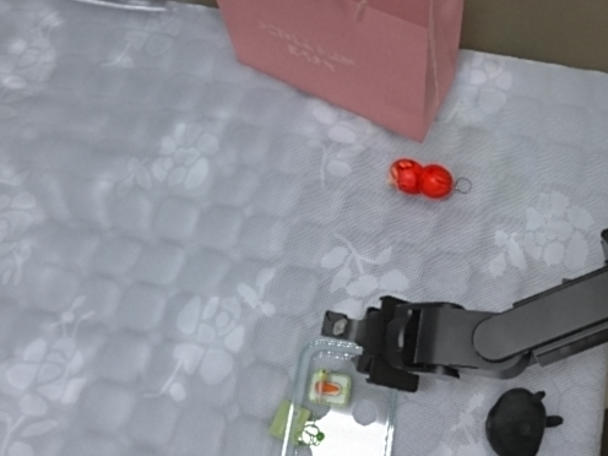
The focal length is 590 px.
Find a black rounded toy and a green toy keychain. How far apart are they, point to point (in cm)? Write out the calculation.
Black rounded toy: at (513, 412), depth ≈ 72.6 cm
Green toy keychain: at (332, 384), depth ≈ 77.2 cm
Offset across the image ≈ 22.8 cm
Depth offset = 77.2 - 72.6 = 4.6 cm
Total distance = √(offset across the image² + depth offset²) = √(22.8² + 4.6²) = 23.3 cm
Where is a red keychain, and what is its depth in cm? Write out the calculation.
Location: (440, 184)
Edge pixels: (388, 172), (453, 185)
Size in pixels = √((453 - 388)² + (185 - 172)²) = 66 px
Actual size ≈ 9.9 cm
Depth = focal length · actual size / size in pixels = 590 · 9.9 / 66 = 88.5 cm
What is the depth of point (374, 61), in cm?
79.5
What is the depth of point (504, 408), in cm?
73.5
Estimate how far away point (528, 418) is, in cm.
71.8
